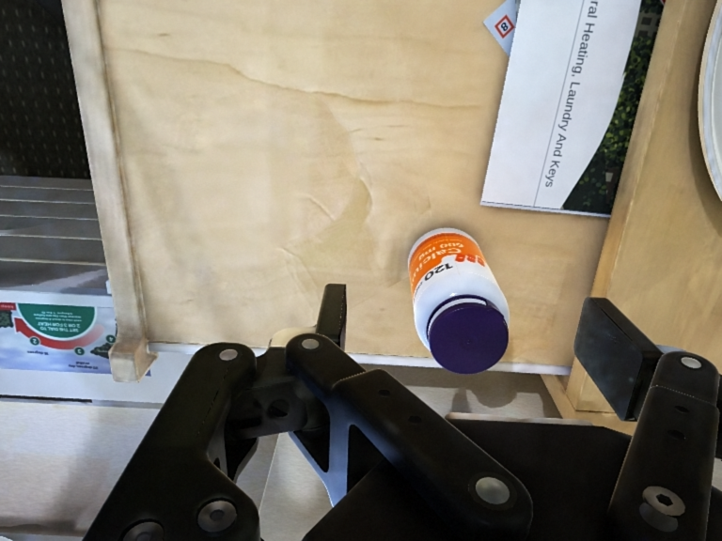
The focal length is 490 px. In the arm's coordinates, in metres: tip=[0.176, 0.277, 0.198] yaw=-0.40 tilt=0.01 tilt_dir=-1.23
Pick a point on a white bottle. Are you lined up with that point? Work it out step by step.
White bottle: at (435, 270)
Where the gripper would land: (419, 194)
Offset right in the image ≈ 0.005 m
Offset up in the image ≈ -0.026 m
Image right, in the arm's axes = (cos(yaw), sin(yaw)) = (cos(-0.40), sin(-0.40)) = (0.921, -0.389)
Image up, in the arm's axes = (-sin(yaw), cos(yaw)) = (0.389, 0.921)
Move = offset right · image right + offset up · image up = 0.005 · (0.921, -0.389) + (-0.026) · (0.389, 0.921) = (-0.006, -0.026) m
New position = tip + move = (0.176, 0.277) + (-0.006, -0.026) = (0.170, 0.251) m
Distance to move = √((-0.006)² + (-0.026)²) = 0.027 m
Lined up (within 0.02 m)? 0.027 ≥ 0.02, so no
